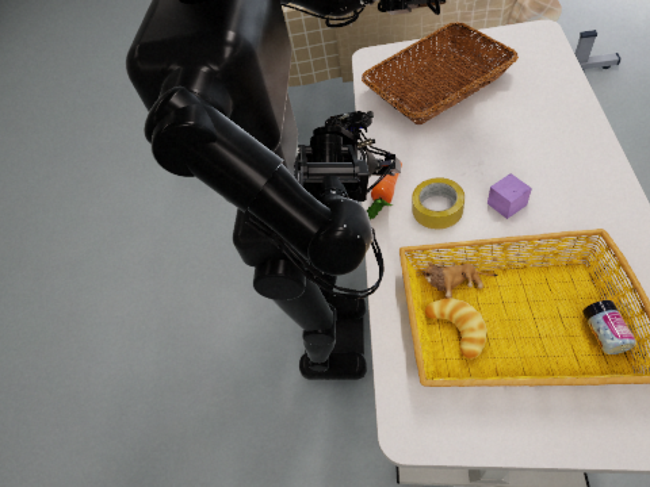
- deeper object, the yellow basket located at (522, 332) vs the brown wicker basket located at (435, 92): The brown wicker basket
- the purple block located at (511, 188) distance from lens: 1021 mm
- the yellow croissant located at (474, 328) observed depth: 877 mm
- the yellow tape located at (452, 188) z distance from camera: 1061 mm
- pixel (336, 10) camera distance: 1056 mm
- pixel (102, 264)-pixel (557, 91) closer to camera: Pixel (557, 91)
- Euclidean the yellow croissant located at (474, 328)–the purple block located at (511, 188): 327 mm
- line length the yellow basket located at (522, 332) to the yellow tape located at (452, 188): 337 mm
